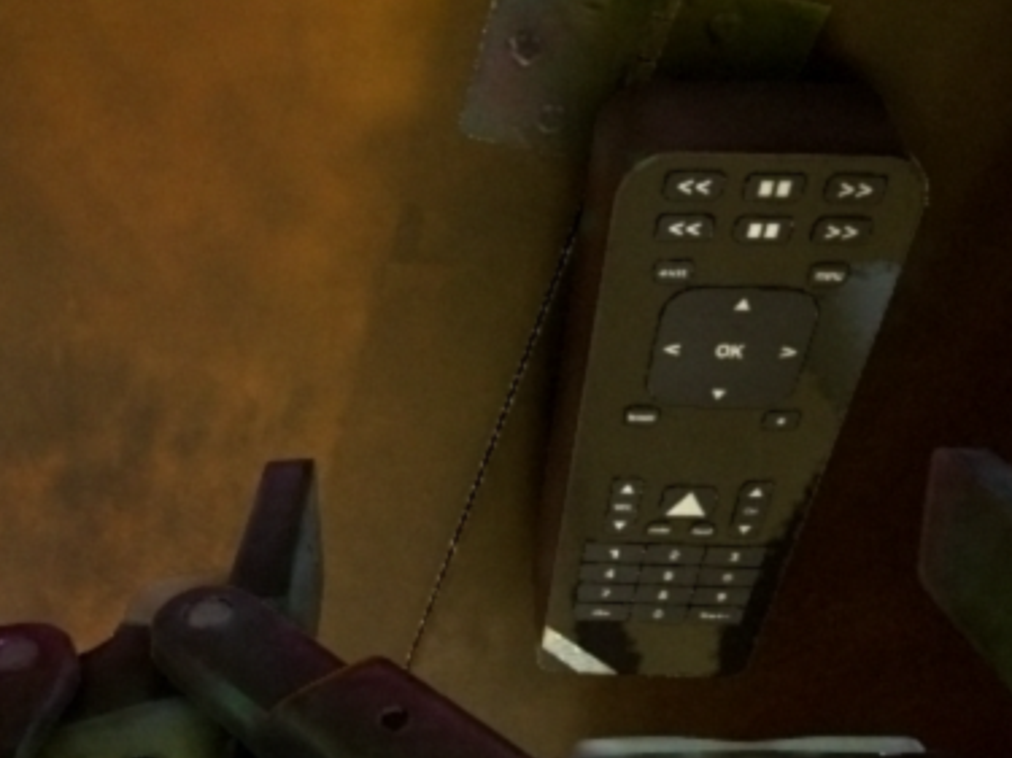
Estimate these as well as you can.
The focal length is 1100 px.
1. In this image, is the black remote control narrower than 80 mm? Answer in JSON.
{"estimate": true}
